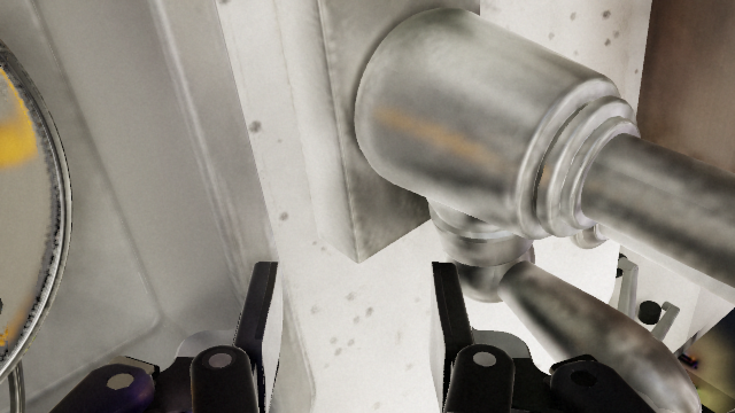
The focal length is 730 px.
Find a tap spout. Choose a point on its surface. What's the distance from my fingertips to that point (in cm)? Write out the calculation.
Where the fingertips would meet: at (355, 292), depth ≈ 19.4 cm
Tap spout: at (701, 230), depth ≈ 12.8 cm
Ahead = object depth - fingertip depth = 12.8 - 19.4 = -6.6 cm
Right of the fingertips ≈ 6.2 cm
Down from the fingertips ≈ -1.9 cm
Straight-line distance = sqrt(ahead^2 + right^2 + down^2) = sqrt((-6.6)^2 + 6.2^2 + (-1.9)^2) = 9.3 cm
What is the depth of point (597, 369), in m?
0.143
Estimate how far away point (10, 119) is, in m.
0.171
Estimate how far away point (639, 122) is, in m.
0.306
